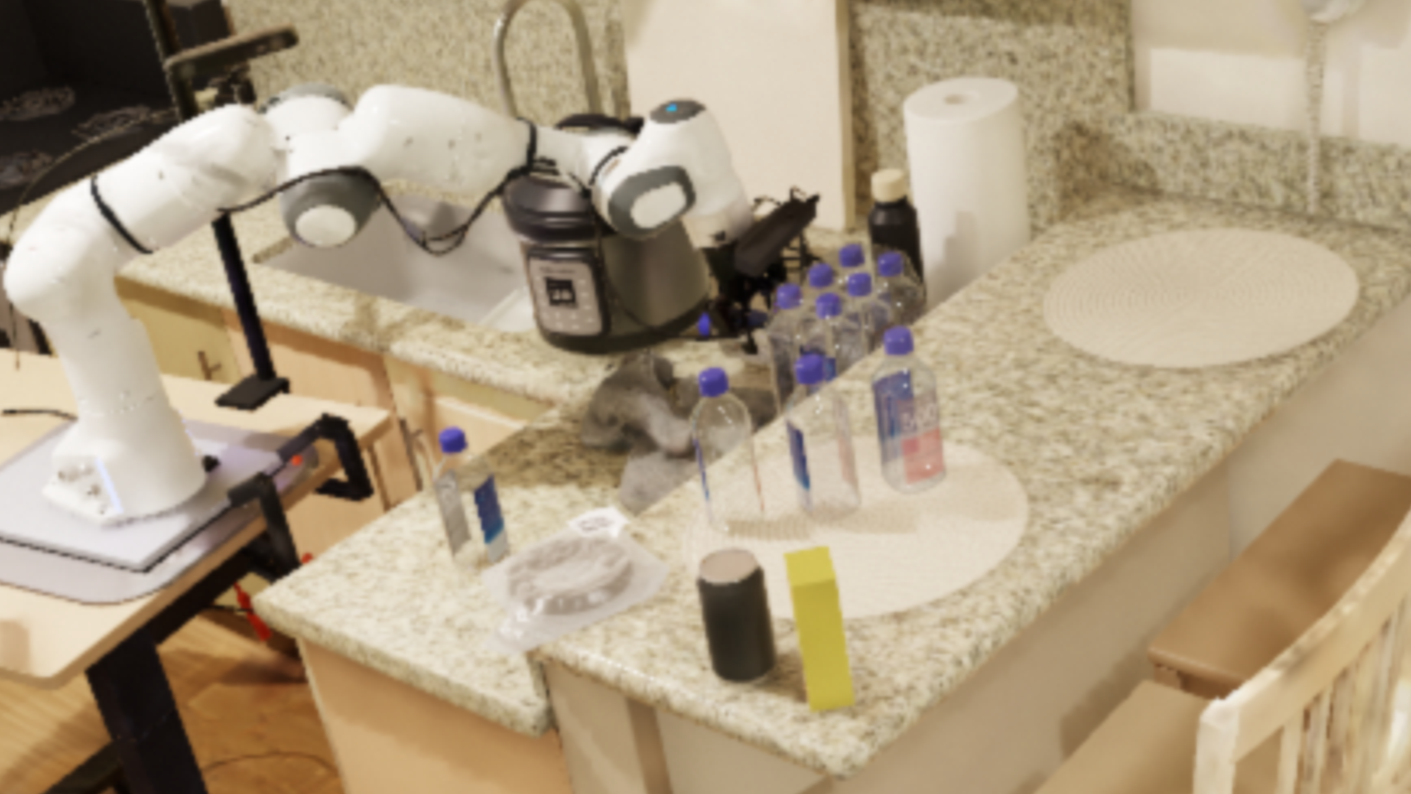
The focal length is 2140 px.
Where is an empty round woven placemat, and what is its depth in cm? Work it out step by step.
Location: (1220, 284)
Edge pixels: (1047, 297), (1358, 297)
Apparent size = 1358 − 1047 = 311 px
Real size ≈ 36.7 cm
Distance from the camera = focal length × real size ÷ apparent size = 2140 × 36.7 ÷ 311 = 252.5 cm
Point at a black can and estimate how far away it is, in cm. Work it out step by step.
Location: (739, 632)
Edge pixels: (725, 550), (749, 683)
Apparent size = √((749 − 725)² + (683 − 550)²) = 135 px
Real size ≈ 13.0 cm
Distance from the camera = focal length × real size ÷ apparent size = 2140 × 13.0 ÷ 135 = 206.1 cm
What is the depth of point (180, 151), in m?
2.477
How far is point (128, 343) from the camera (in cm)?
263.3
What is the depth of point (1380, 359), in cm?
278.9
